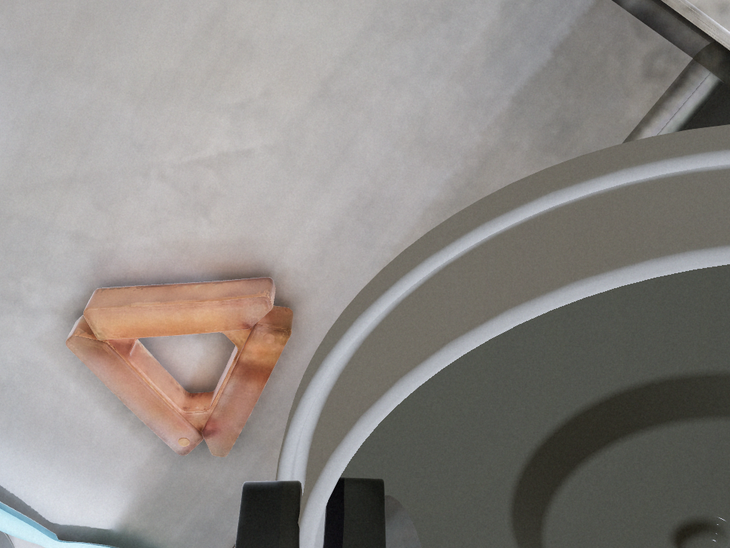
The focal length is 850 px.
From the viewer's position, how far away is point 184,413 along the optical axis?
13.58 inches

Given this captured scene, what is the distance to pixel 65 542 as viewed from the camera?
390mm

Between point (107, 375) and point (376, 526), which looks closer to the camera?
point (376, 526)

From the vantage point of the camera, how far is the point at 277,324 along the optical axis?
12.69 inches

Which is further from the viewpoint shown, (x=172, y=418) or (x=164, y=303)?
(x=172, y=418)

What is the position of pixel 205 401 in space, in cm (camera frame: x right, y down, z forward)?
(-6.6, 5.3, 35.0)

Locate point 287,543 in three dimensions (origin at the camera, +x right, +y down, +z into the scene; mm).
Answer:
(-9, 30, 94)

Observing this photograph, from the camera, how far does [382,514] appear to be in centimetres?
9.7

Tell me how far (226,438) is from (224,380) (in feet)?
0.094

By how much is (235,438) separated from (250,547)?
0.860 feet

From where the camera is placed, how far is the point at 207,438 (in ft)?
1.147

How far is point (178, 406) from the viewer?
1.130 feet

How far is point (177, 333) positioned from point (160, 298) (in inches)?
0.58

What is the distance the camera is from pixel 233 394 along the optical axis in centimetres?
33.7

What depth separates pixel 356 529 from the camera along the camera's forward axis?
95 mm

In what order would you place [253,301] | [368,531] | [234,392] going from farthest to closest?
[234,392]
[253,301]
[368,531]
